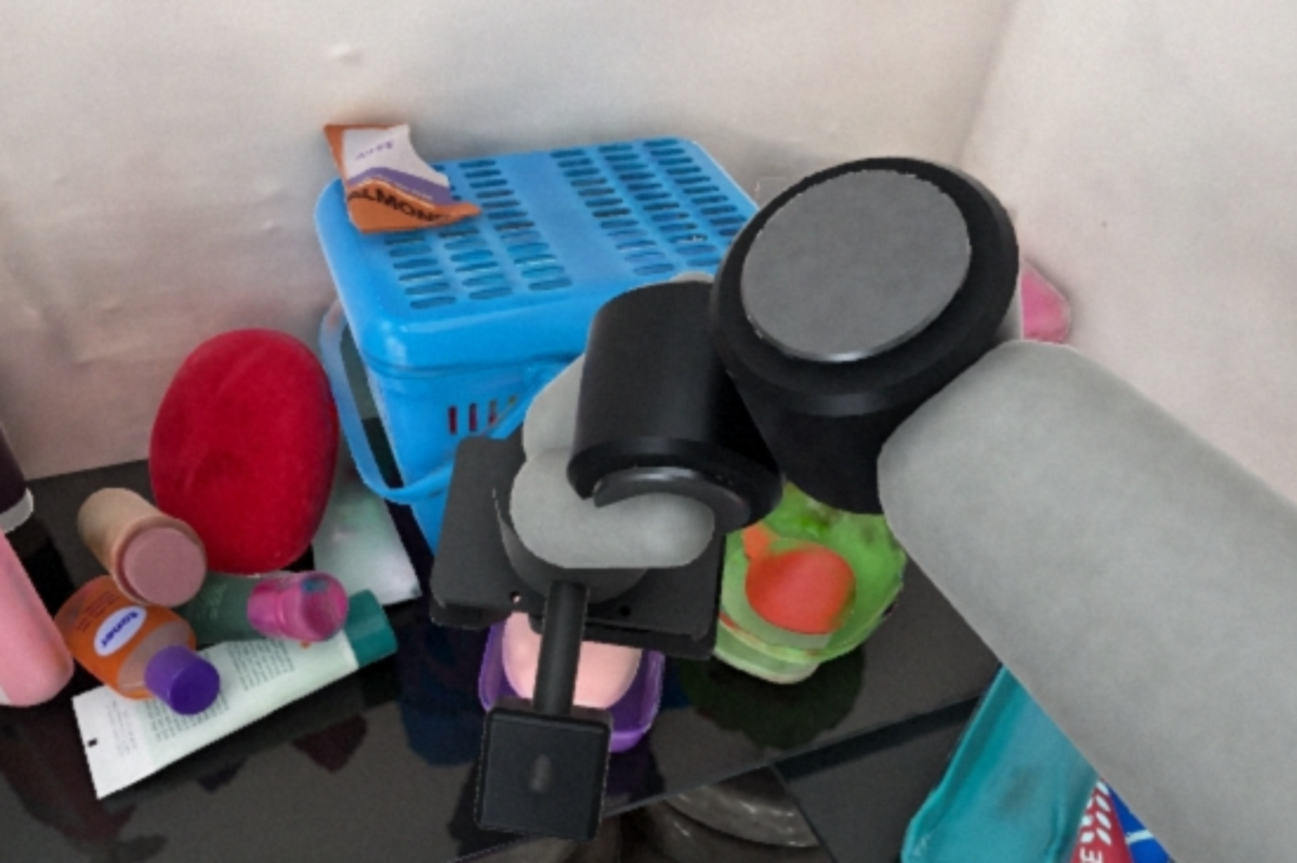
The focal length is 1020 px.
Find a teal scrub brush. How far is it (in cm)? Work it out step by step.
Pixel: (1005, 776)
Edge pixels: (943, 766), (1077, 838)
Apparent size = sqrt((1077 - 943)^2 + (838 - 766)^2) = 152 px
True size ≈ 6.6 cm
Depth = focal length * true size / apparent size = 1020 * 6.6 / 152 = 44.3 cm
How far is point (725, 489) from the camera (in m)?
0.255
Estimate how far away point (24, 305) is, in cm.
49.0
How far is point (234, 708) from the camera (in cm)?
43.9
